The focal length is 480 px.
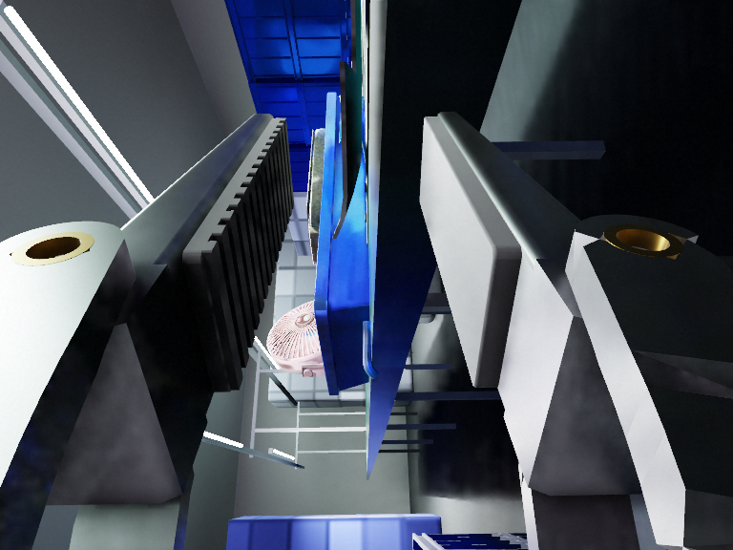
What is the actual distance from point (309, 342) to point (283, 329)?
5.7cm

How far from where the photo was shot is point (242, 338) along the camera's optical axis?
0.063 metres

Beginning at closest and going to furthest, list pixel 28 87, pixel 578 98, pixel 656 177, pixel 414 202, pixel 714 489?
pixel 714 489, pixel 414 202, pixel 656 177, pixel 28 87, pixel 578 98

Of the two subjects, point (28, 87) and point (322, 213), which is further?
point (28, 87)

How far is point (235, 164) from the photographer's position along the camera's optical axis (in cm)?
7.4

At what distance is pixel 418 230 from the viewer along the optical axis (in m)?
0.201

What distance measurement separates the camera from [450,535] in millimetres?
1740

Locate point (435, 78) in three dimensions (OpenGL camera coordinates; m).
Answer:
(0.018, 0.052, -0.126)

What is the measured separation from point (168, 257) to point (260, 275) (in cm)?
2.6

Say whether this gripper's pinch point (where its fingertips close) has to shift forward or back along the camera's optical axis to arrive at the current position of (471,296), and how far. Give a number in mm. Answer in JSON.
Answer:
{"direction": "back", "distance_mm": 47}

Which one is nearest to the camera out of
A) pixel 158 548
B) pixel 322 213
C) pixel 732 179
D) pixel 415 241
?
pixel 158 548

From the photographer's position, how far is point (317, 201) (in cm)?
54.3

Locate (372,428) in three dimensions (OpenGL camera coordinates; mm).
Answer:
(11, -262, -815)

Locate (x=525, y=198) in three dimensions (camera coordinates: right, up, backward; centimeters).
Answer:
(2.0, 1.0, -6.0)

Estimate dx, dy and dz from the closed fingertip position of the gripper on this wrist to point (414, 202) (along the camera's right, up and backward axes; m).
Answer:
(0.021, 0.002, -0.073)

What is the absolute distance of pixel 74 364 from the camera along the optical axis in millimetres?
29

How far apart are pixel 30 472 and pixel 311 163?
58.9 centimetres

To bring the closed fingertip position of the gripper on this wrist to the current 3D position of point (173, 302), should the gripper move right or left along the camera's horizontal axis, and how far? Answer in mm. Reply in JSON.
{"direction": "left", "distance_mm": 17}

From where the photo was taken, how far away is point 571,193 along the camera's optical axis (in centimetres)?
172.3

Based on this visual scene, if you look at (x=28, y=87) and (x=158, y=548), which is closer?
(x=158, y=548)

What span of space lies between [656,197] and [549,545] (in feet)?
4.609

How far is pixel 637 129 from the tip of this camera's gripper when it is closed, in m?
1.459

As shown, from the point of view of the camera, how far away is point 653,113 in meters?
1.232

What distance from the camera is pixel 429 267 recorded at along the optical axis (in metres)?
0.236

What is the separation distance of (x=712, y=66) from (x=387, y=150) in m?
1.211

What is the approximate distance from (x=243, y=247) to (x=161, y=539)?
3.5 centimetres

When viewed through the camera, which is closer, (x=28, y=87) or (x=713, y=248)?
(x=713, y=248)
